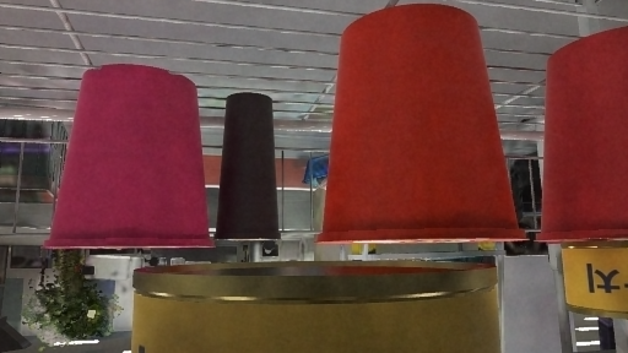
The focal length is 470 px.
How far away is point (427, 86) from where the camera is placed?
8.57 inches

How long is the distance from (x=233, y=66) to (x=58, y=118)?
0.748 meters

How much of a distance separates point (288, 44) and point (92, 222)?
0.785 metres

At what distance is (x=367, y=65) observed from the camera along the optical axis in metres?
0.232

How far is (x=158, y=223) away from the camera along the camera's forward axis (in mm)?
280

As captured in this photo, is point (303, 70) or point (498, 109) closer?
point (303, 70)

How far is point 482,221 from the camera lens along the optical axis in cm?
20.5

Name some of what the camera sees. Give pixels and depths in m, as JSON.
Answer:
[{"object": "orange red container", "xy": [399, 131], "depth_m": 0.215}, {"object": "magenta container", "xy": [115, 196], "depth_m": 0.275}, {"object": "dark cup", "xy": [258, 195], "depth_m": 0.339}, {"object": "white wire rack", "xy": [85, 53], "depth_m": 0.283}]

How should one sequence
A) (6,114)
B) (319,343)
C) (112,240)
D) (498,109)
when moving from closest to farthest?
(319,343) < (112,240) < (6,114) < (498,109)

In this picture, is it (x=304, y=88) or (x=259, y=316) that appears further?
(x=304, y=88)

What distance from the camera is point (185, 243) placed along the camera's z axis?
288mm

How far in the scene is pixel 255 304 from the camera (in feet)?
0.217

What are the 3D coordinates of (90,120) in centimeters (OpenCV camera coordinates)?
(-14.0, -3.5, 29.1)

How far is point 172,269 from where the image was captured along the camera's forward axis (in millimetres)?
110

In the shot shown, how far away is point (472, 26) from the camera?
0.239m

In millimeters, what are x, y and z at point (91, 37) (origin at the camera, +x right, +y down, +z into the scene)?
(-452, -283, 947)

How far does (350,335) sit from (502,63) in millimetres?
1158

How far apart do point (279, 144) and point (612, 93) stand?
161.9cm
